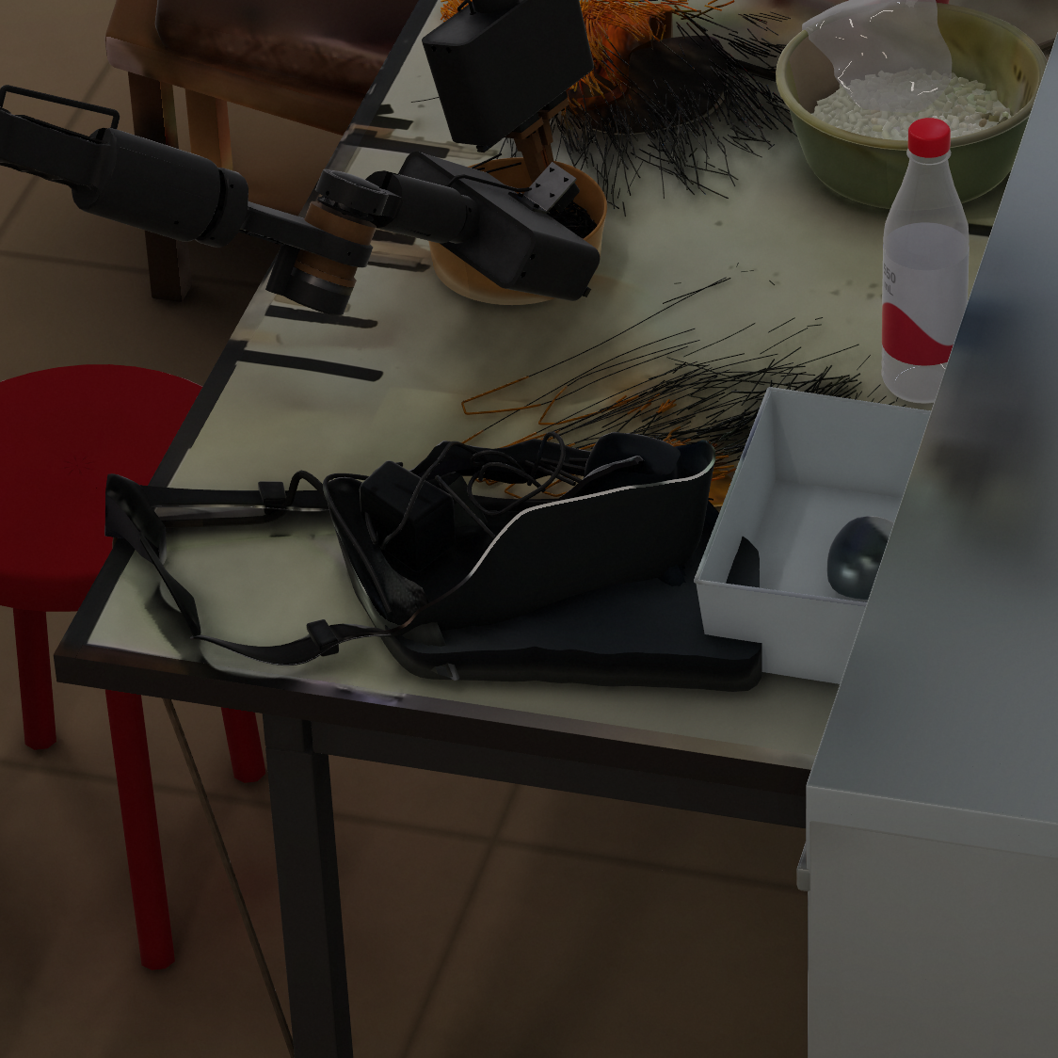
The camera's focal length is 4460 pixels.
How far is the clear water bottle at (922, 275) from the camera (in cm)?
325.3
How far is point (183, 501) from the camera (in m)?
3.230
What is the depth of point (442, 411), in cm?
334.1
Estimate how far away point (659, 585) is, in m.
3.118
